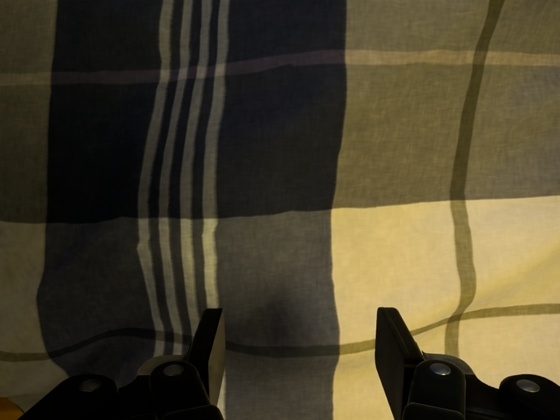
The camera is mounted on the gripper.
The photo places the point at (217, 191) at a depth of 239 millimeters.
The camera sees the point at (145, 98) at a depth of 258 millimeters.
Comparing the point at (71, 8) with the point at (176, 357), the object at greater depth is the point at (71, 8).
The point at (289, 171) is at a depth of 244 millimeters.
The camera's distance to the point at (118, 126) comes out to 259 millimeters.
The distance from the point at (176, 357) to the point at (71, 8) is 219 millimeters.
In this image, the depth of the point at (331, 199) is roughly 256 millimeters.
